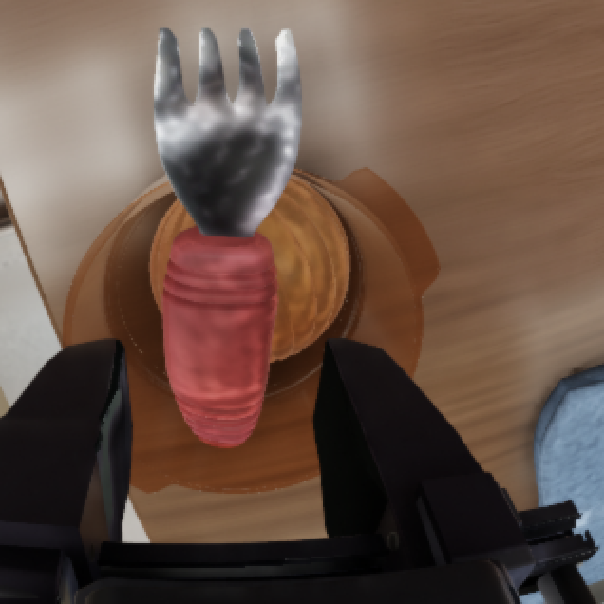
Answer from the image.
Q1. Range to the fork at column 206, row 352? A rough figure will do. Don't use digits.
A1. Five inches

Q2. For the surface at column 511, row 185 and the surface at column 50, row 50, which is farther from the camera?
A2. The surface at column 511, row 185

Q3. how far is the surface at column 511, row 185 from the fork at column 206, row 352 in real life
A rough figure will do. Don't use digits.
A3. Four inches

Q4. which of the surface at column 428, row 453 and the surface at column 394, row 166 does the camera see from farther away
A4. The surface at column 394, row 166

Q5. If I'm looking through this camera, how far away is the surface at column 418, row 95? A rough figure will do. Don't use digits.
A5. Six inches

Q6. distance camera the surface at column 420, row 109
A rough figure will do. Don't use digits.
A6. Six inches

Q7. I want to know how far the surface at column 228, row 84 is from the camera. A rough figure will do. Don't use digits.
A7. Five inches

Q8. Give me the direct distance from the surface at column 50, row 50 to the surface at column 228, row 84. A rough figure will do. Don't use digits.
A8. Two inches

